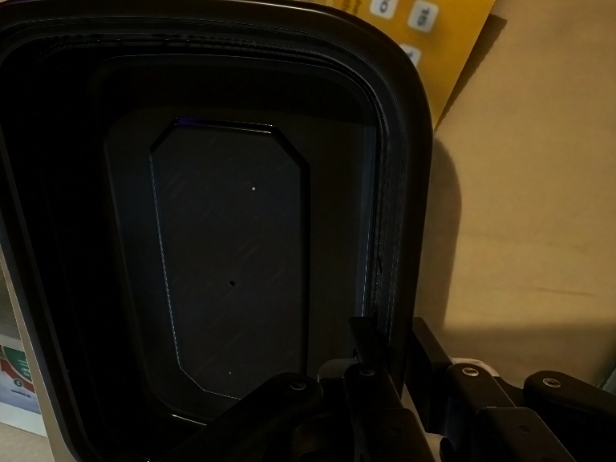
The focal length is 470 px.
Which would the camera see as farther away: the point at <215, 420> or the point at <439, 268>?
the point at <439, 268>
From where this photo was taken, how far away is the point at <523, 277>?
178 mm
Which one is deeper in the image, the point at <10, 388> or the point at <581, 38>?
the point at <10, 388>
